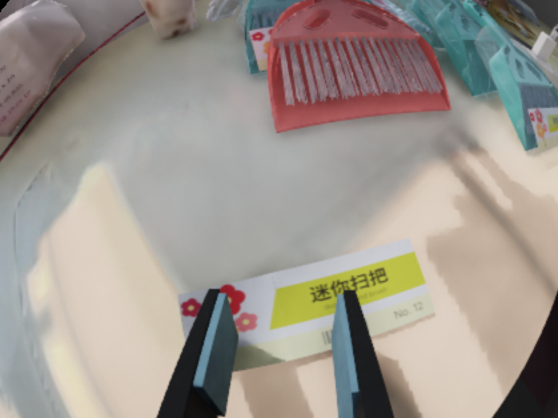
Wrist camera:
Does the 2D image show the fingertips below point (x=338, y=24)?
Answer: yes
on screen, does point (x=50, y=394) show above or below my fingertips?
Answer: below
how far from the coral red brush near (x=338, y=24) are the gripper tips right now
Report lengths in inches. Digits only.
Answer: 7.5
